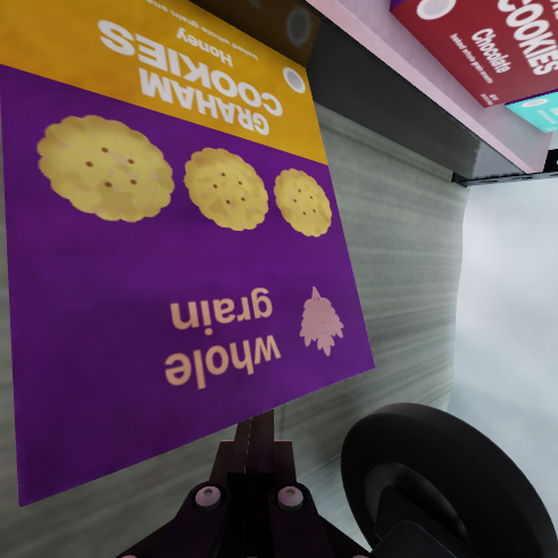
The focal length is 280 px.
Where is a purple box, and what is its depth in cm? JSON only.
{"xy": [150, 294], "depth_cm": 8.7}
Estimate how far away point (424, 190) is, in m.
0.354
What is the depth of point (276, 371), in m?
0.107
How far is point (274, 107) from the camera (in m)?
0.142
